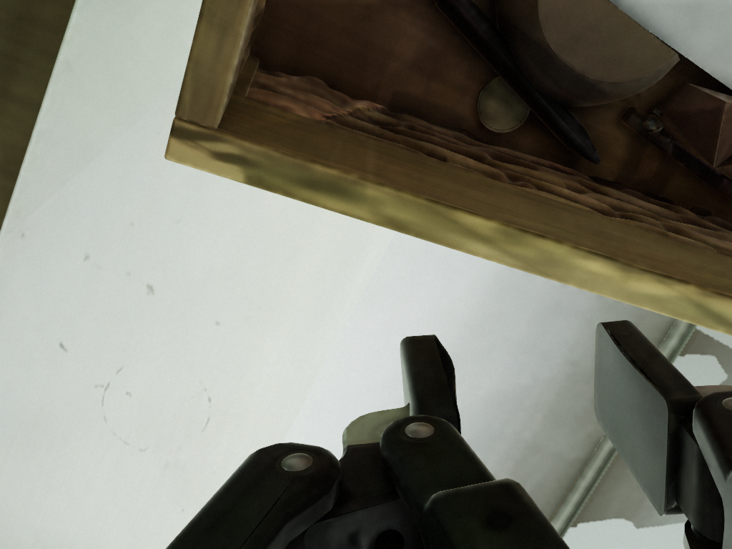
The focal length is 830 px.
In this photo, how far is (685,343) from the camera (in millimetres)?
576

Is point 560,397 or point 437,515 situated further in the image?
point 560,397

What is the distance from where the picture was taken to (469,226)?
20.4 cm

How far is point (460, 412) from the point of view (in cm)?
60.0

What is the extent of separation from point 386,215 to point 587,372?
1.419 ft

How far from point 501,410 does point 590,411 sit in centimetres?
6.7

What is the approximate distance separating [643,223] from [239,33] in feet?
0.496

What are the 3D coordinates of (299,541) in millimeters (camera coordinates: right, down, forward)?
(-9, 37, 114)

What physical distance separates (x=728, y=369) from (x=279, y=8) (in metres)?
0.385

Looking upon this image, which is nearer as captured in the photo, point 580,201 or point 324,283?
point 580,201

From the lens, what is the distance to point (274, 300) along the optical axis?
1.832 ft

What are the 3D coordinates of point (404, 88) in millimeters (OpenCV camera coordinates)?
(14, -67, 300)

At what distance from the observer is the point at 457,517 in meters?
0.094

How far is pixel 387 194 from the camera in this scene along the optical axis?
0.200 meters

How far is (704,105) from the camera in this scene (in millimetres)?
283

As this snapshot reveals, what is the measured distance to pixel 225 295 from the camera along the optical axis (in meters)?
0.554

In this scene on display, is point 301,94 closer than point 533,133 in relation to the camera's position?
Yes
